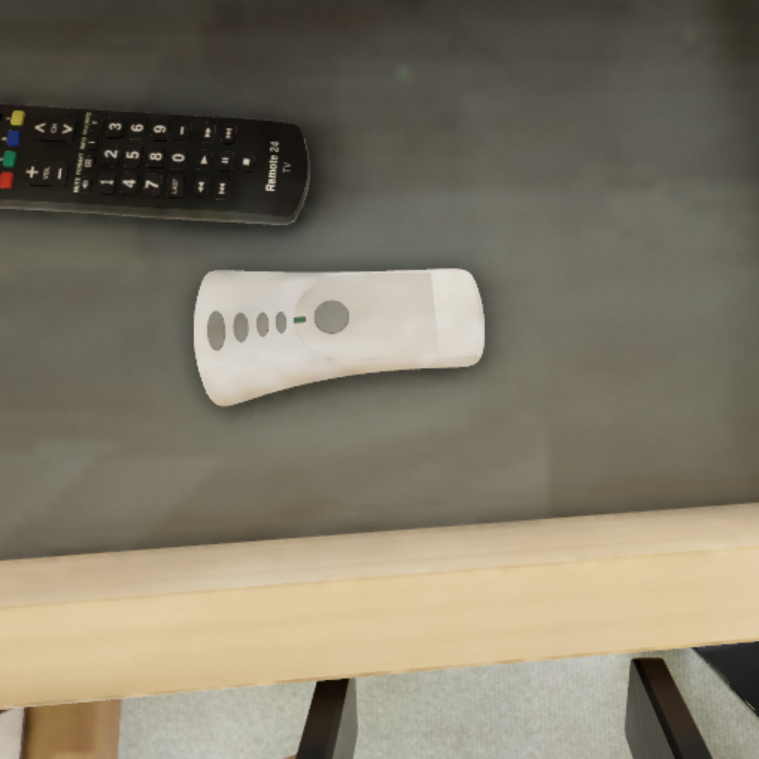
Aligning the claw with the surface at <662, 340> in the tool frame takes four inches right and two inches up.
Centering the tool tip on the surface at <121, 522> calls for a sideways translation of six inches left.
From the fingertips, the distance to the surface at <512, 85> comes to twelve inches.
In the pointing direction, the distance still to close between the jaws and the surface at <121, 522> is five inches.
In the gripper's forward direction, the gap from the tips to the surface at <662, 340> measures seven inches.
